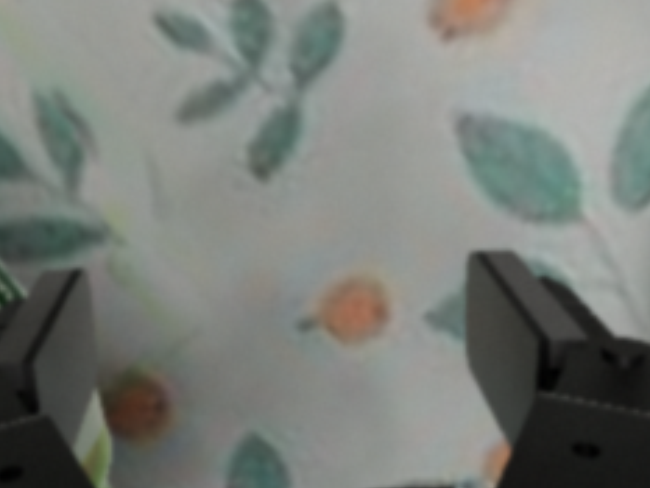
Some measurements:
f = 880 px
Operator: In this picture, how far from the camera is the spot at (x=62, y=408)? Tell me briefly.
Robot: Estimated at 5.0 inches.
Operator: At what distance from the camera does the spot at (x=71, y=369) appear? Tell me briefly.
Robot: The camera is 5.2 inches from the spot at (x=71, y=369).
Operator: How far does the spot at (x=481, y=372) sit from the spot at (x=612, y=481)? Tell me briefly.
Robot: I get 2.7 inches.
